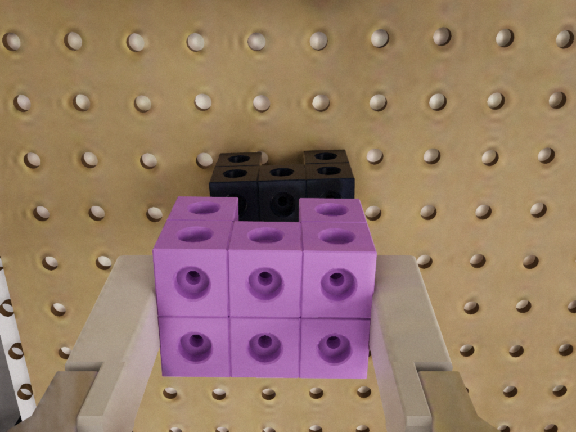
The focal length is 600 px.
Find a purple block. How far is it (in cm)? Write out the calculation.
Position in the image: (233, 324)
Edges: (155, 286), (373, 289)
Span in pixels = sqrt((373 - 155)^2 + (289 - 286)^2) = 218 px
True span ≈ 5.9 cm
Depth = focal length * true span / span in pixels = 600 * 5.9 / 218 = 16.2 cm
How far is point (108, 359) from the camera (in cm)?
13.4
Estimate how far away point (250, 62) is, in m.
0.249
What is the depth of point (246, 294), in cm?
16.2
